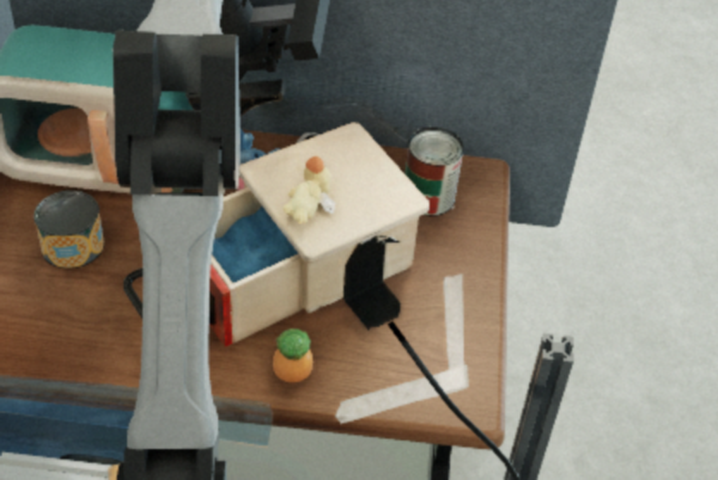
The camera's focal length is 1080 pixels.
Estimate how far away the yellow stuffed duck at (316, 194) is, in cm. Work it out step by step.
Physical size ≈ 4.2 cm
Opposite edges: (299, 184), (334, 204)
Apparent size = √((334 − 299)² + (204 − 184)²) = 40 px
Depth = focal length × physical size / apparent size = 1080 × 4.2 / 40 = 113.4 cm
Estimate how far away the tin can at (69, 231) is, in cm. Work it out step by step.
Physical size ≈ 8.2 cm
Opposite edges: (63, 191), (75, 268)
Apparent size = √((75 − 63)² + (268 − 191)²) = 78 px
Depth = focal length × physical size / apparent size = 1080 × 8.2 / 78 = 113.5 cm
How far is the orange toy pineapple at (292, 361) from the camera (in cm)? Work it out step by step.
Physical size ≈ 5.1 cm
Opposite edges: (292, 328), (292, 381)
Apparent size = 381 − 328 = 53 px
Depth = focal length × physical size / apparent size = 1080 × 5.1 / 53 = 103.9 cm
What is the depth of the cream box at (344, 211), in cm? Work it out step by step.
Physical size ≈ 21.1 cm
Opposite edges: (309, 139), (397, 318)
Apparent size = √((397 − 309)² + (318 − 139)²) = 199 px
Depth = focal length × physical size / apparent size = 1080 × 21.1 / 199 = 114.5 cm
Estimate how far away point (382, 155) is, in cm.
115.7
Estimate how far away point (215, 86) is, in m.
0.813
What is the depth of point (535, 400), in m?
0.675
